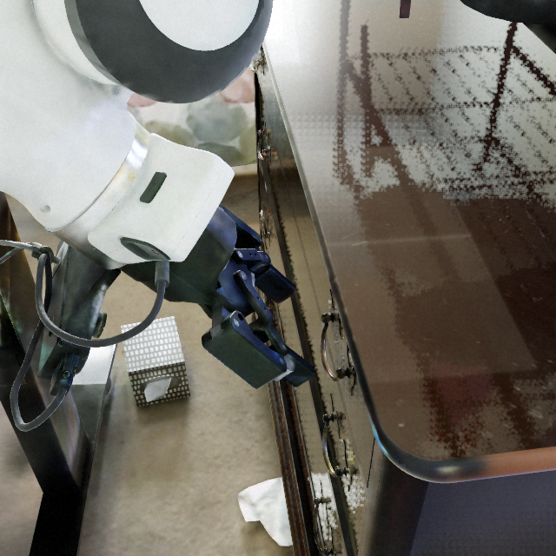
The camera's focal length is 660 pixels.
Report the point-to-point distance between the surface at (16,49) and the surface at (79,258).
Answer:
about 15.8 cm
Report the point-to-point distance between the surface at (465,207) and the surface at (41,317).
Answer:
about 33.8 cm
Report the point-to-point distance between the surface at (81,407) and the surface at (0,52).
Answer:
about 94.5 cm
